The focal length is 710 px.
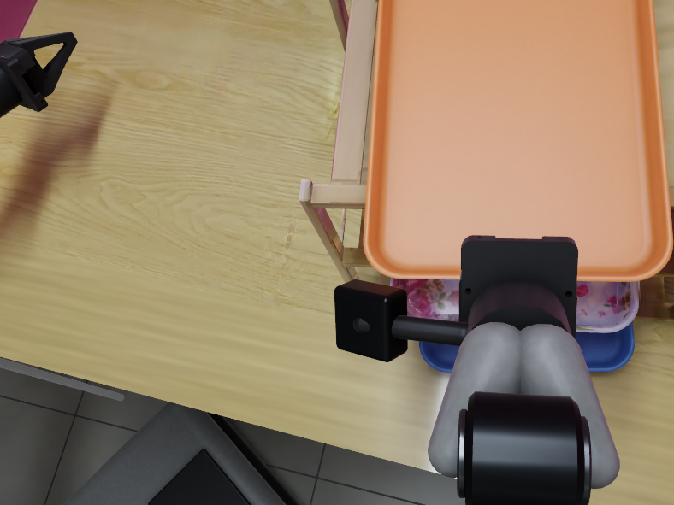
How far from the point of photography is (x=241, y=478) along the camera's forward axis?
4.519ft

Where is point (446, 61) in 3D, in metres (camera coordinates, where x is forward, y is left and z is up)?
(0.601, -0.093, 0.162)

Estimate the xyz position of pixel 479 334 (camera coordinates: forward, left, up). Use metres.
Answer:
(0.363, -0.073, -0.042)

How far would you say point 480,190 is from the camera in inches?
21.96

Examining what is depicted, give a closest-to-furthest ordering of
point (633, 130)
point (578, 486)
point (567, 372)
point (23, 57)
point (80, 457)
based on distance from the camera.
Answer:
1. point (578, 486)
2. point (567, 372)
3. point (633, 130)
4. point (23, 57)
5. point (80, 457)

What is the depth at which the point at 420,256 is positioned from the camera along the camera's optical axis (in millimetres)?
549

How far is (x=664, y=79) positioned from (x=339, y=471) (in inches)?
45.72

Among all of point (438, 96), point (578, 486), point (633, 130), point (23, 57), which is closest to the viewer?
point (578, 486)

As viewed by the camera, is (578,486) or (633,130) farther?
(633,130)

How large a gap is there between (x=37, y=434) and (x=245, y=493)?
62.2cm

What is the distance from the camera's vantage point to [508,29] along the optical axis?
0.600 m

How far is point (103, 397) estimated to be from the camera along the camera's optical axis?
5.524 feet

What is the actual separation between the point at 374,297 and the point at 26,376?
1.557 metres

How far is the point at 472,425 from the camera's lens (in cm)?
31.8

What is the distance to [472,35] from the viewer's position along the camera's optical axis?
605mm

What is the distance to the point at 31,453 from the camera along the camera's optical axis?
1.674 m

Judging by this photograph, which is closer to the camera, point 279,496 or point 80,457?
point 279,496

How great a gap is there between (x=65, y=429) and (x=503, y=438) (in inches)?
61.91

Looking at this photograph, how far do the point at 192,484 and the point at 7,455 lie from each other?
0.582 meters

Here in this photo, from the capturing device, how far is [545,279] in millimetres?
408

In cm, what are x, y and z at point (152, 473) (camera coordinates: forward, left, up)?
(140.9, 36.2, -43.6)

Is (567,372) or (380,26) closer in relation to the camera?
(567,372)

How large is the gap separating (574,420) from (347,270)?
17.21 inches
